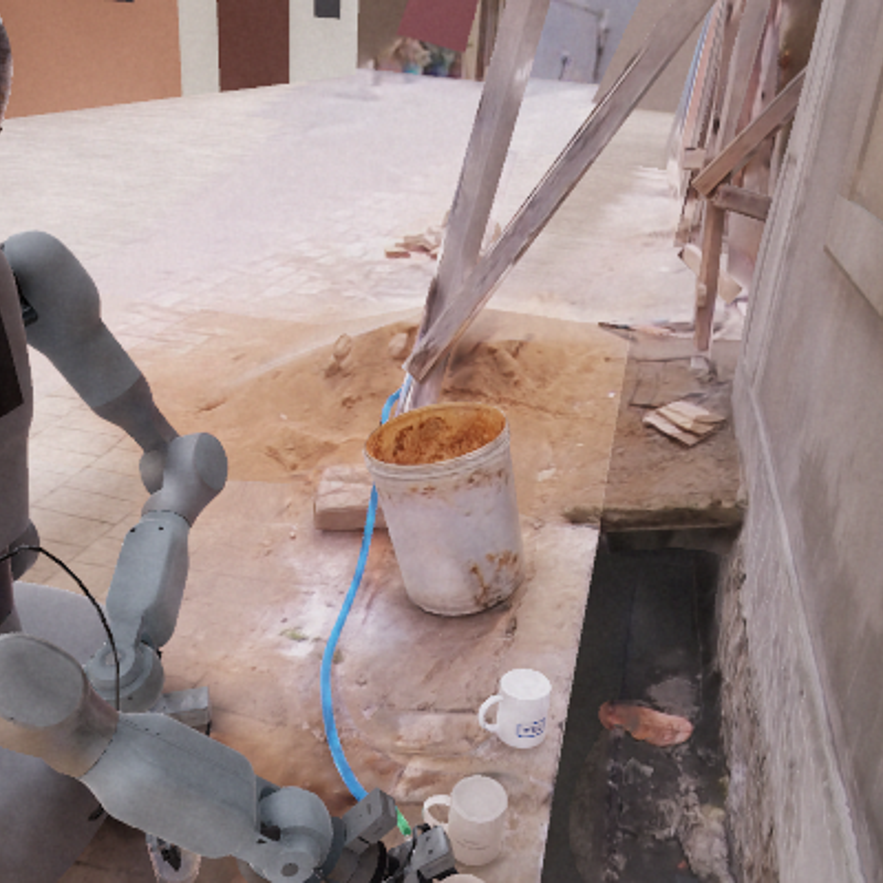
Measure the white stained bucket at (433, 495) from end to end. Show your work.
Actual size ≈ 46.7 cm
Opposite edges: (426, 406), (485, 611)
Apparent size = √((485 − 426)² + (611 − 406)²) = 213 px
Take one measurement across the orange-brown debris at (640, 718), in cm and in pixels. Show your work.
Actual size ≈ 21.6 cm
Opposite edges: (600, 708), (692, 732)
Apparent size = √((692 − 600)² + (732 − 708)²) = 95 px
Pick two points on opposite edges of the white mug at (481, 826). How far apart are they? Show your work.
Actual size ≈ 11.3 cm
Opposite edges: (452, 790), (500, 848)
Apparent size = √((500 − 452)² + (848 − 790)²) = 75 px
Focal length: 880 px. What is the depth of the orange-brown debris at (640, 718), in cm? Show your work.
Depth = focal length × actual size ÷ apparent size = 880 × 21.6 ÷ 95 = 200.1 cm
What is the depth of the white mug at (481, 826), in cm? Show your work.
Depth = focal length × actual size ÷ apparent size = 880 × 11.3 ÷ 75 = 132.6 cm
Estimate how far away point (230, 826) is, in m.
0.91
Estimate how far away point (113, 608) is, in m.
1.13
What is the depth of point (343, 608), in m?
1.86
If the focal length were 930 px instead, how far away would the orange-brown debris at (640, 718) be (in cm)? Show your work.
Depth = focal length × actual size ÷ apparent size = 930 × 21.6 ÷ 95 = 211.5 cm
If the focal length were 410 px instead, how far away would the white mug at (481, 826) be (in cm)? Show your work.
Depth = focal length × actual size ÷ apparent size = 410 × 11.3 ÷ 75 = 61.8 cm
